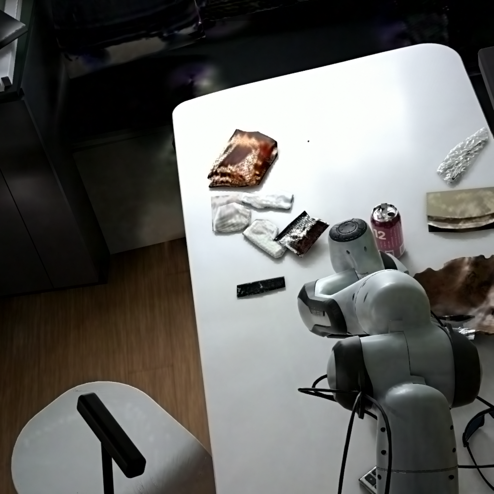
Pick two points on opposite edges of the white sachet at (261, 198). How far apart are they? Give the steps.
Physical size: about 12.5 cm
Edges: (241, 197), (292, 200)
Size in pixels = sqrt((292 - 241)^2 + (200 - 197)^2) = 51 px
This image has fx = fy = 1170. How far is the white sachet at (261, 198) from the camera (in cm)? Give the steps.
Distance = focal length * physical size / size in pixels = 1170 * 12.5 / 51 = 286.8 cm
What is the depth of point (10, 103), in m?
3.098
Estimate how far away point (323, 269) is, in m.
2.588
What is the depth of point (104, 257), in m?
3.732
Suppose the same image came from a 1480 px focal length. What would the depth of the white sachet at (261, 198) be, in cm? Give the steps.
Distance = focal length * physical size / size in pixels = 1480 * 12.5 / 51 = 362.7 cm
